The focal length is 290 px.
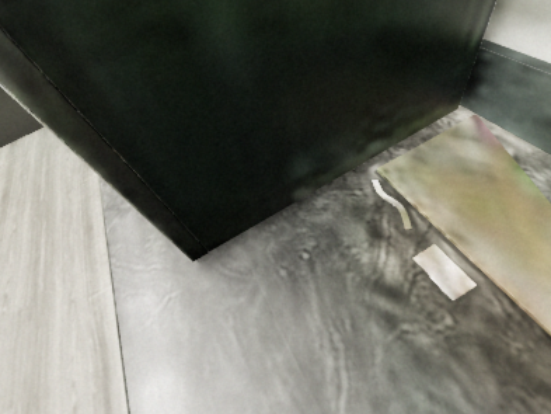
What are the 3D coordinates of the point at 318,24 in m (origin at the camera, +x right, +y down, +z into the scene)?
(0.036, -0.157, 0.232)

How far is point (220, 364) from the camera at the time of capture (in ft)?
1.10

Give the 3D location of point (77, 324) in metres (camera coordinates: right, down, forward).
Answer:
(-0.912, 0.526, 1.365)

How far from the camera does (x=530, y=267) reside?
31.8 cm

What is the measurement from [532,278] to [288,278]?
25.4 cm

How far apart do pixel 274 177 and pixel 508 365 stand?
288mm

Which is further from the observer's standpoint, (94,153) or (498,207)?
(498,207)

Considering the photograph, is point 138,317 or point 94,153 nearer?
point 94,153

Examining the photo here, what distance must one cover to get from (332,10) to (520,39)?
0.29 meters

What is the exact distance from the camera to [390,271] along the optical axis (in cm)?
35.0

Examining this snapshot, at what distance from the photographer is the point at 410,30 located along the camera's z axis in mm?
284

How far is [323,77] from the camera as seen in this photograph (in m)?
0.28

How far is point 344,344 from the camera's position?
1.057 feet

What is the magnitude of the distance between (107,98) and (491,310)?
401mm

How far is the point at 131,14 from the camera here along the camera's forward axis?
0.17 m

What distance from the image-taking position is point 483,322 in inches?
12.14

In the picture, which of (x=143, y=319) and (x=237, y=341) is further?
(x=143, y=319)
